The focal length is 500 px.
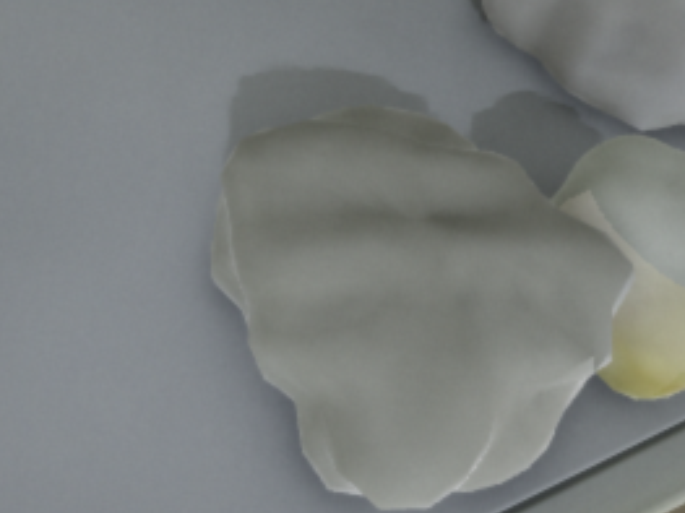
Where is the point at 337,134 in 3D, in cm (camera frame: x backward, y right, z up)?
(-14.7, -0.2, 3.5)

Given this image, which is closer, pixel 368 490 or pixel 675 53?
pixel 368 490

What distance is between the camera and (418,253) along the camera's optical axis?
13.2 centimetres

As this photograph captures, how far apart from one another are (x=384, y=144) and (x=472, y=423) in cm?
8.0

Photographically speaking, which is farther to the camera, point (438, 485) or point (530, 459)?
point (530, 459)

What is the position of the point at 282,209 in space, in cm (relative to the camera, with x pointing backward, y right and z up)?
(-13.6, -1.6, 1.2)

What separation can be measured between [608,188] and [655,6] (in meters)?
0.11

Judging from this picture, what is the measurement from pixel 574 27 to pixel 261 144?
17.8 centimetres

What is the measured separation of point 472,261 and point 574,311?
29mm

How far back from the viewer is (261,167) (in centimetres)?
14.1

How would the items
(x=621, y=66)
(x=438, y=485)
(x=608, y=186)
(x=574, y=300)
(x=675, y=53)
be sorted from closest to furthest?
(x=438, y=485), (x=574, y=300), (x=608, y=186), (x=675, y=53), (x=621, y=66)

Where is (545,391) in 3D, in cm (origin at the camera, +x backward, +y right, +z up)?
(-14.4, 5.6, -3.8)

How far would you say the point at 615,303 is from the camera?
146mm

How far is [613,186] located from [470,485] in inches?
3.85

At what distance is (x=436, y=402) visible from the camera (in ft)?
0.38

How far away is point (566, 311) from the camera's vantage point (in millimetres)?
136

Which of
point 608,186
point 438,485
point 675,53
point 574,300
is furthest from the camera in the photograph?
point 675,53

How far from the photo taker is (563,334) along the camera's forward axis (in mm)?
133

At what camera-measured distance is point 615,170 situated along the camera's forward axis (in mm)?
167

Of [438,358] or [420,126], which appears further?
[420,126]

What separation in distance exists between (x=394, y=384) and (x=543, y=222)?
0.06 metres

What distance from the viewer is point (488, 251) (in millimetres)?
137

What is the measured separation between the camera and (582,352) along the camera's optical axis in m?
0.13
